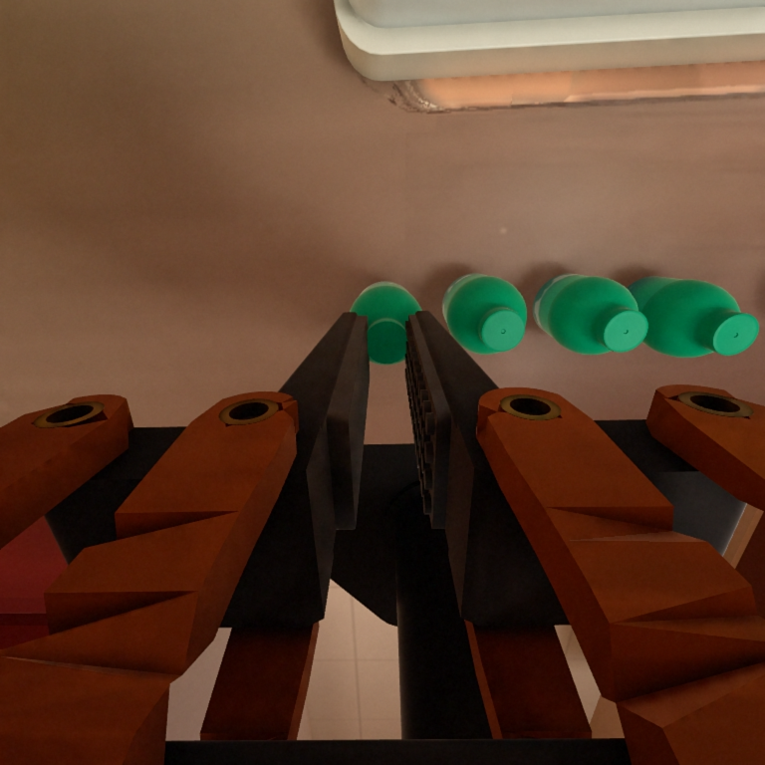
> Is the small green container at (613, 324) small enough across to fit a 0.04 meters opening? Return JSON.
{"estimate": true}
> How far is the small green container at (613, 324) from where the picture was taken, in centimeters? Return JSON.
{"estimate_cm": 10.5}
